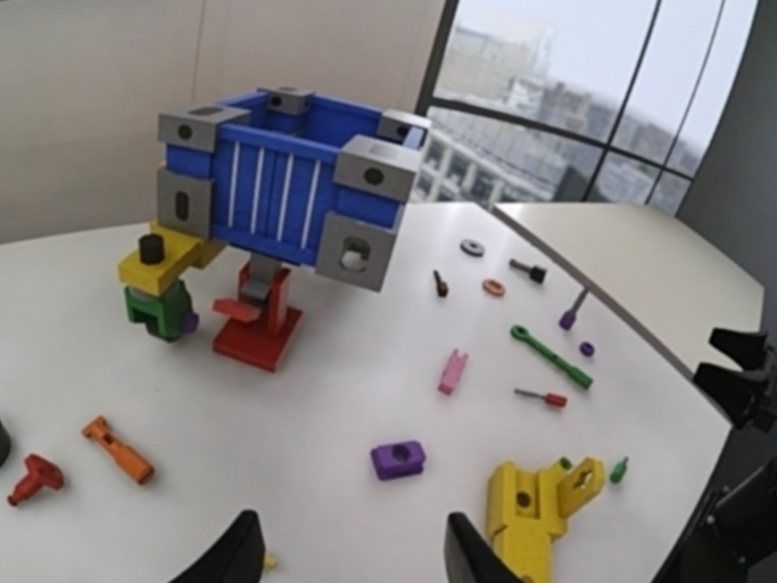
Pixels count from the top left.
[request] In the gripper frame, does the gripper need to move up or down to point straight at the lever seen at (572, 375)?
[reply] Down.
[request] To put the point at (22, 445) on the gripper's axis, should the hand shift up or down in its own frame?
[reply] Down.
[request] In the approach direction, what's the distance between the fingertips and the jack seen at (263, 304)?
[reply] 27.3 cm.
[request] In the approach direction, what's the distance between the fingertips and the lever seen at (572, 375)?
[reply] 34.4 cm.
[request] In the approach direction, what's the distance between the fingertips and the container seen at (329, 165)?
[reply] 21.6 cm.
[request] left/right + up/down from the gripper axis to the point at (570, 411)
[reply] Right 25.2 cm; down 12.1 cm.
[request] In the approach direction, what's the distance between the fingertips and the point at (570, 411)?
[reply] 29.7 cm.
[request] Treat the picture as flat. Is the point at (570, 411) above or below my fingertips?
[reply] Above.
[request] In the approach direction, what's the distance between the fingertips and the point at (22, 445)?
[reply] 11.0 cm.
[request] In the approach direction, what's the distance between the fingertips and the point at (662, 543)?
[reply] 13.3 cm.
